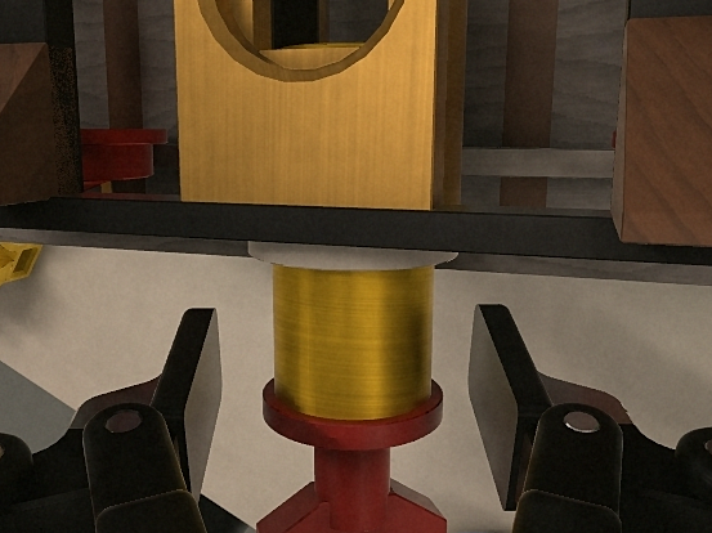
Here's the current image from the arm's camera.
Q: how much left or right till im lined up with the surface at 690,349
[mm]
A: right by 124
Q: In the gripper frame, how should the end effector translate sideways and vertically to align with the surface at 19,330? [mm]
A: left by 150, then down by 96
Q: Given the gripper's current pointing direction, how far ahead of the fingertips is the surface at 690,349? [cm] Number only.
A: 8.7
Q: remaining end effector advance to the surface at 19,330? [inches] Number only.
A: 6.7
